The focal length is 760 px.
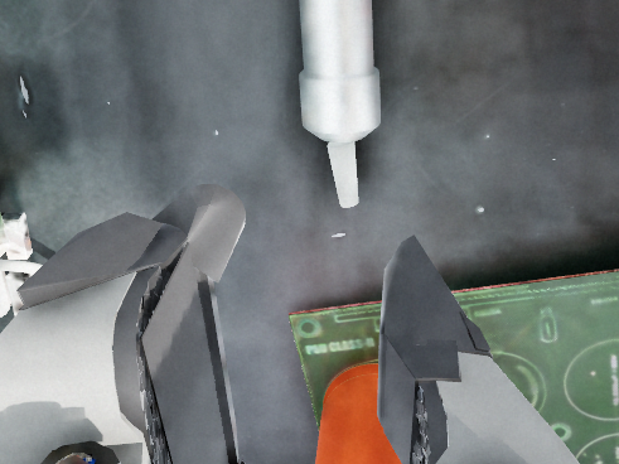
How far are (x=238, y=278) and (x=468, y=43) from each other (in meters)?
0.10

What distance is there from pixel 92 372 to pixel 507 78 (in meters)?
0.15

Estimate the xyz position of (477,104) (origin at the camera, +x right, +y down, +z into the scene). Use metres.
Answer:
(0.046, -0.035, 0.208)

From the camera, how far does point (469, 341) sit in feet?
0.35

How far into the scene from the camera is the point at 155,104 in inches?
8.22

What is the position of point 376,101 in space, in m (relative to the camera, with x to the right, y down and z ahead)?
(0.017, -0.033, 0.194)

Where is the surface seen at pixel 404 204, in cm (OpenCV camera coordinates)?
(2.7, -0.8, 22.1)

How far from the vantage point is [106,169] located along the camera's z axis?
0.22 metres

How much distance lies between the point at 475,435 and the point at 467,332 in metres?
0.02

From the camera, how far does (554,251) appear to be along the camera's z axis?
22.7cm

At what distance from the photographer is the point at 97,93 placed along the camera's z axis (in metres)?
0.21

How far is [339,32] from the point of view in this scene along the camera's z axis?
7.19 inches

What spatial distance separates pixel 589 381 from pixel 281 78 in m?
0.13

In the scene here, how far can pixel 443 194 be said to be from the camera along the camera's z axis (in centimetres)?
22.0

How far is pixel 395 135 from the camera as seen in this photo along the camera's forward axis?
212 mm

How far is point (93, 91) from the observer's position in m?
0.21
